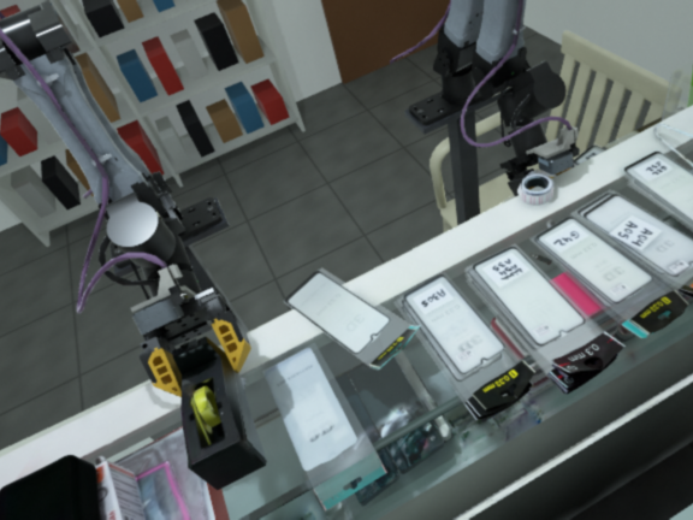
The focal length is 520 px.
Depth to the chair at (649, 84), please. Use a full sentence.
Answer:
The distance from the camera to the chair at (649, 84) is 52.1 inches.
How far into the scene is the black tape dispenser at (213, 464), counting from the camera? Use a full sentence.
Answer:
The camera depth at the black tape dispenser at (213, 464) is 20.3 inches.
am i right that pixel (667, 484) is further from camera than pixel (646, 178)
Answer:
Yes
What's the z-distance of the screen protector pack at (325, 303) from the camera? Use a full sentence.
Answer:
Along the camera's viewing axis, the screen protector pack at (325, 303) is 30.8 inches out.
